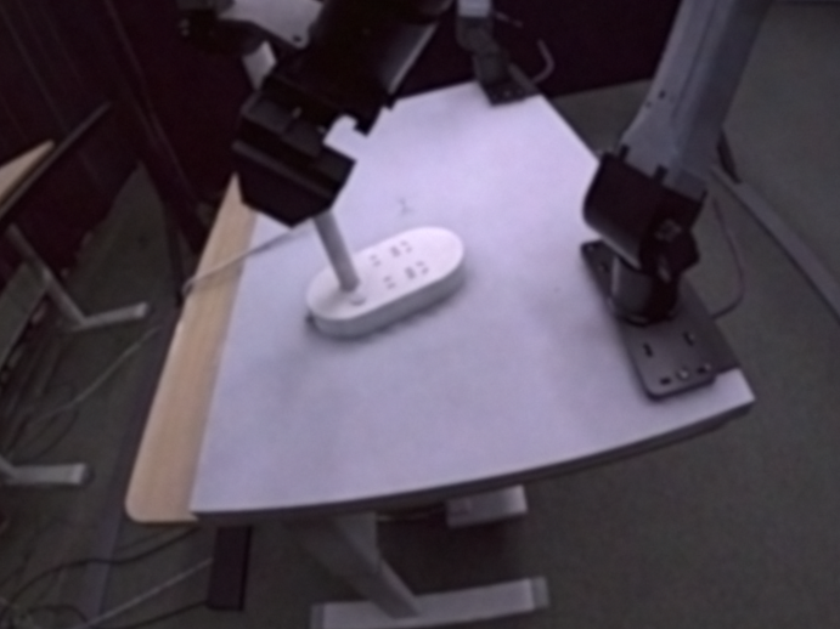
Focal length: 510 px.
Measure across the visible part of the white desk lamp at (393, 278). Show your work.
Physical size ≈ 15.6 cm
Edge pixels: (320, 272), (461, 284)
Size in the image = sqrt((461 - 320)^2 + (284 - 272)^2) = 142 px
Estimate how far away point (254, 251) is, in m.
0.70
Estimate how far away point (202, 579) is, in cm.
99.5
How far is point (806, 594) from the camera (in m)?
0.55
